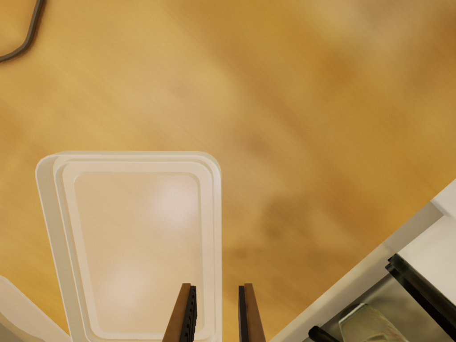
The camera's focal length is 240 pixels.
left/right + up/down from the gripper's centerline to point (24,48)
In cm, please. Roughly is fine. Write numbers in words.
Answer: Left by eleven centimetres, up by thirteen centimetres
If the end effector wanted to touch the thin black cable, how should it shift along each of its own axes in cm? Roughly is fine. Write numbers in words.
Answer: Left by ten centimetres, up by fourteen centimetres, forward by four centimetres
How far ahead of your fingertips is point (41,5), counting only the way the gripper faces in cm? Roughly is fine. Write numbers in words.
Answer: Four centimetres
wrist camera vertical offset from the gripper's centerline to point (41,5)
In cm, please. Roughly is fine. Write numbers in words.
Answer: Up by fifteen centimetres
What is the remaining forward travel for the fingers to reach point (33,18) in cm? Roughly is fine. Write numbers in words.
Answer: Four centimetres
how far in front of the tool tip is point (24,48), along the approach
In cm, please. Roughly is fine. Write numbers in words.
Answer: Four centimetres
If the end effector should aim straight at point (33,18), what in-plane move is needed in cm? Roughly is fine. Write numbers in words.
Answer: Left by ten centimetres, up by fifteen centimetres
